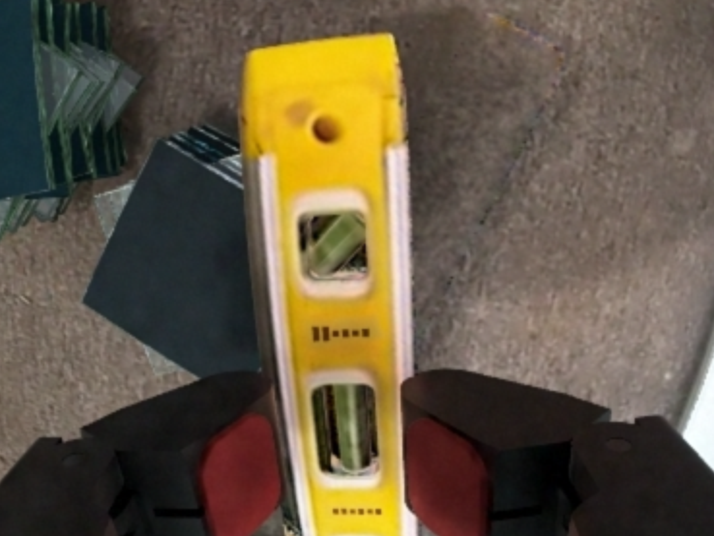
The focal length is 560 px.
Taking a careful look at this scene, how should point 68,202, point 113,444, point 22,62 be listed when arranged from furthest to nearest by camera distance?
point 68,202, point 22,62, point 113,444

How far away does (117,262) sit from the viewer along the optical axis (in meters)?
0.24

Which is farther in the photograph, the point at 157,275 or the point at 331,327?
the point at 157,275

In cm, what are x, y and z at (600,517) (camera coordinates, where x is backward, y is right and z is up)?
(-8.7, 4.3, -4.4)

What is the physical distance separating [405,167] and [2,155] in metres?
0.17

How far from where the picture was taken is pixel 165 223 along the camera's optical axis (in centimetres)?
23.1

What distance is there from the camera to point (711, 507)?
83mm

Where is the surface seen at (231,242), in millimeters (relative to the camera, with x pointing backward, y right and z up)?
(-232, -53, 11)

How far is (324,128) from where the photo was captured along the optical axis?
145 millimetres

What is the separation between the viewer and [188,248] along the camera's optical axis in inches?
9.20

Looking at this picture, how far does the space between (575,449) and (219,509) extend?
88 mm

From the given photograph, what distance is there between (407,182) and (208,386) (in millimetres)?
82

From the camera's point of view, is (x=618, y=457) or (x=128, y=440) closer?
(x=618, y=457)

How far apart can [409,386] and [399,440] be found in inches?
0.86

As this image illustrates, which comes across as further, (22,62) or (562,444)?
(22,62)

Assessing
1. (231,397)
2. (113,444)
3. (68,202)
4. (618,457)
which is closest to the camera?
(618,457)

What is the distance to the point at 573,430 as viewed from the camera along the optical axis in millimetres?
121

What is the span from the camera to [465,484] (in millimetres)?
124

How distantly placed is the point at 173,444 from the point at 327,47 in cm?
10.7

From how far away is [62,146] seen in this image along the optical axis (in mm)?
211

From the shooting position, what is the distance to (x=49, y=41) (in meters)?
0.20

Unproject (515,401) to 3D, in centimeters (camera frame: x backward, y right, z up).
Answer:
(-13.8, 4.1, -3.4)

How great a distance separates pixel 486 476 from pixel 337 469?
66 mm
